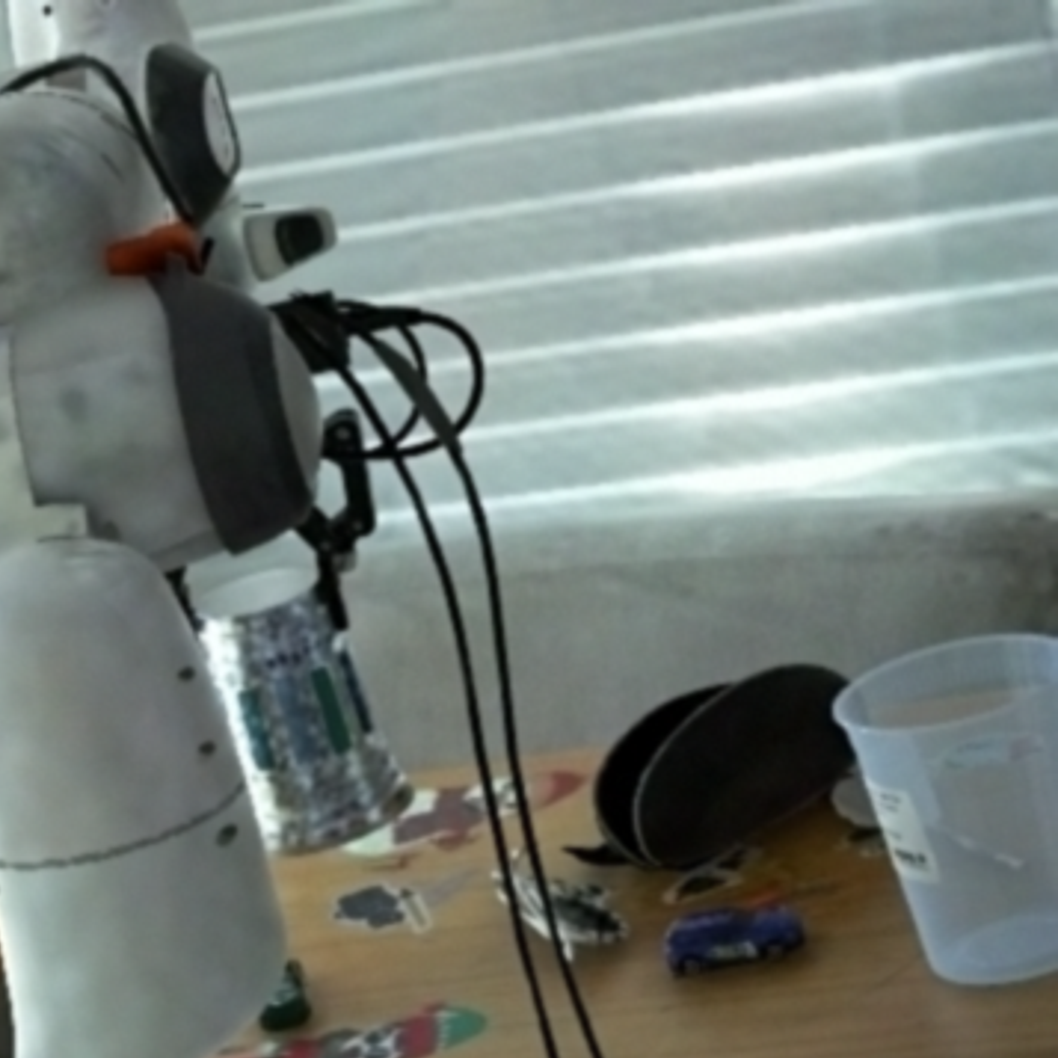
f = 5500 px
> In this image, is the small blue toy car at column 745, row 935 narrower than 0.01 m? True or false?
False.
> distance camera the black oval case at column 656, row 813
2.8 m.
> How far off is the small blue toy car at column 745, row 935 from whoever took this picture?
2.7 m.
